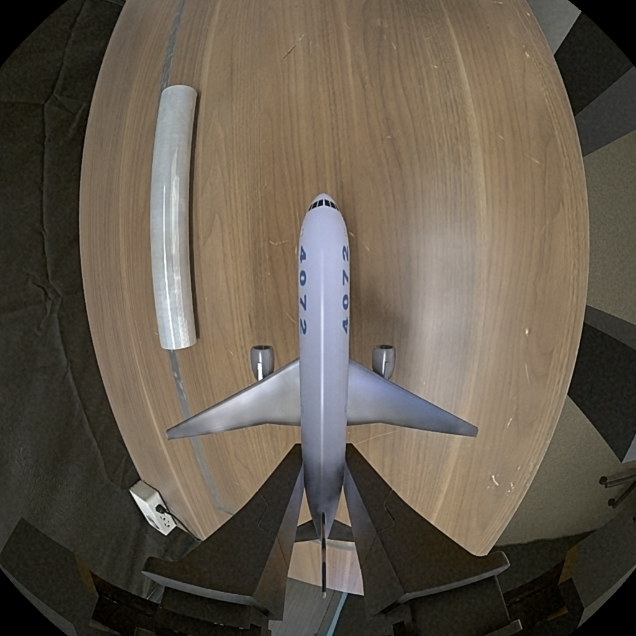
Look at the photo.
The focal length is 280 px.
<question>How far away from the viewer does the white box at (x=153, y=504) sit in inches? Leave out the unit.</question>
<answer>18.1</answer>
<question>Of the long pale grey cylinder at (x=192, y=263) and the spot at (x=260, y=359), which sits deeper in the scene?</question>
<answer>long pale grey cylinder at (x=192, y=263)</answer>
<question>distance from camera to the spot at (x=476, y=444) in inches? Leave out the unit.</question>
<answer>9.2</answer>
<question>How far does the camera sit from the spot at (x=156, y=482) in inches? Leave out the unit.</question>
<answer>18.8</answer>
